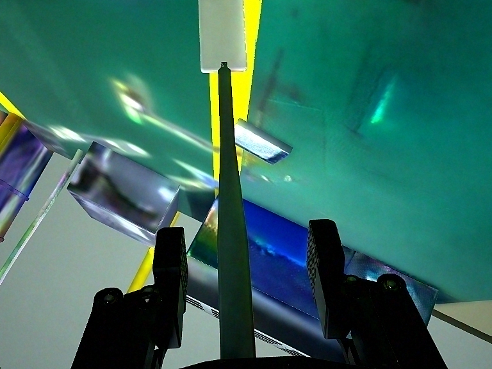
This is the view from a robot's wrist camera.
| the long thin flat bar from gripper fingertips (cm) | 8.3 |
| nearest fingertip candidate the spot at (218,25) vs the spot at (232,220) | spot at (232,220) |
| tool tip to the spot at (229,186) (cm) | 3.6 |
